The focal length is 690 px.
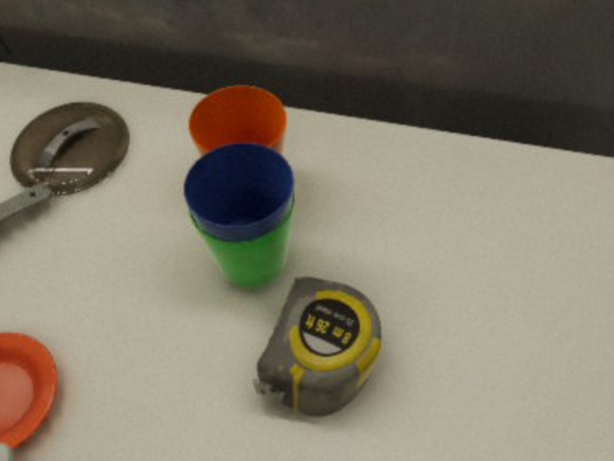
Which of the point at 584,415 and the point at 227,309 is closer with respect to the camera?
the point at 584,415

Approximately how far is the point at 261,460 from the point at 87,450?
123 millimetres

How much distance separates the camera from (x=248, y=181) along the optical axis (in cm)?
52.8

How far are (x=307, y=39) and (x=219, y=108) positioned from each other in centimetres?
42.9

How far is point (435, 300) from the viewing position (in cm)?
53.1

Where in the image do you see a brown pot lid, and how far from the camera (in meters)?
[56,151], 0.615 meters

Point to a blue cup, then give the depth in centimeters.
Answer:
[242,183], 52.9 centimeters

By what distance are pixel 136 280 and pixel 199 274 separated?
0.167ft

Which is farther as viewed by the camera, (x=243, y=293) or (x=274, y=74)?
(x=274, y=74)

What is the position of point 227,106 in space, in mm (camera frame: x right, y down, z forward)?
(-67, -104, 575)

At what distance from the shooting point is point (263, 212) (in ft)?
1.80

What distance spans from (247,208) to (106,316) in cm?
13.9

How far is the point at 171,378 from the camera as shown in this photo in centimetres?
50.1

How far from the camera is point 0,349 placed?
510 mm

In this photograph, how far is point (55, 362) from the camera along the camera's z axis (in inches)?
20.17

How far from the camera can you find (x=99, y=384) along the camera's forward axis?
50.1 cm

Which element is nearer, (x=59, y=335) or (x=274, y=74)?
(x=59, y=335)

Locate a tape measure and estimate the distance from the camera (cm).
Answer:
(336, 360), 45.4 cm

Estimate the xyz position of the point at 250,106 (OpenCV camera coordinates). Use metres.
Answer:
(-0.048, -0.104, 0.576)

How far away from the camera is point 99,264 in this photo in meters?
0.56
